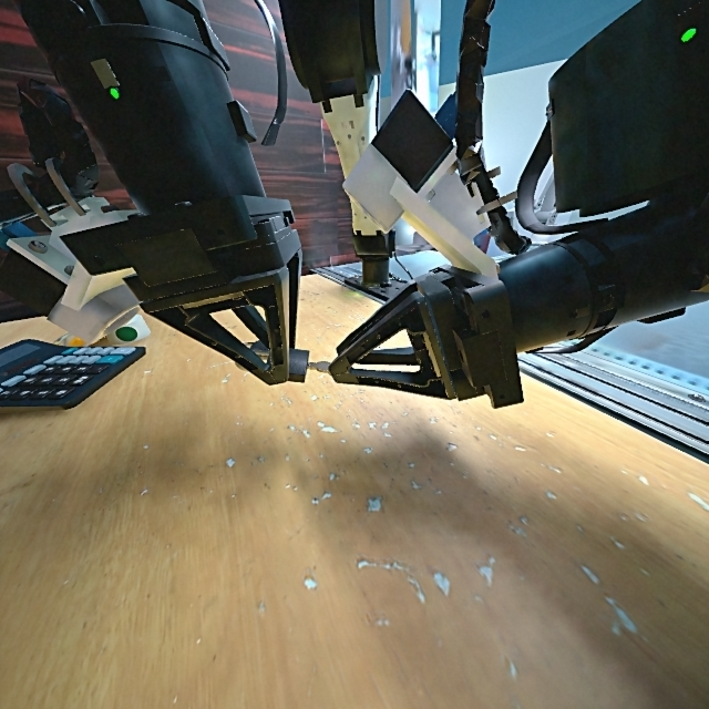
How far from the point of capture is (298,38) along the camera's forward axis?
0.22m

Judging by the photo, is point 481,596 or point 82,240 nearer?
point 82,240

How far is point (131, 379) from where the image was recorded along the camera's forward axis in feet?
0.91

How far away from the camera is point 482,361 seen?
4.12 inches

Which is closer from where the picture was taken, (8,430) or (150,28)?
(150,28)

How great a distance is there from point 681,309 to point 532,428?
11.9 centimetres

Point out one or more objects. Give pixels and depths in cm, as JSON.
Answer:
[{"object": "black calculator", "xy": [33, 373], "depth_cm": 26.8}]

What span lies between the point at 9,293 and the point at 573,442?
1.242 feet

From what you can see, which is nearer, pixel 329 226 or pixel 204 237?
pixel 204 237

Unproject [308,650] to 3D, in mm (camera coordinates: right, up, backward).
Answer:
(-21, -135, -102)

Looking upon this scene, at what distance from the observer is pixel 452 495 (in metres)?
0.15

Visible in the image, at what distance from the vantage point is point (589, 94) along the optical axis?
0.299ft

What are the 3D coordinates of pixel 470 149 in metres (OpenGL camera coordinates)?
(0.049, 0.087, -0.095)

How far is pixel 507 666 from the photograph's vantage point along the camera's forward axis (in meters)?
0.10

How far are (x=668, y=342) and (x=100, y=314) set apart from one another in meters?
0.58

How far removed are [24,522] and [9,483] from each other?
0.05 m

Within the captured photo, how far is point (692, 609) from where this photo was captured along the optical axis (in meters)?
0.11

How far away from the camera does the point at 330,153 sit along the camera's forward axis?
63.8 centimetres
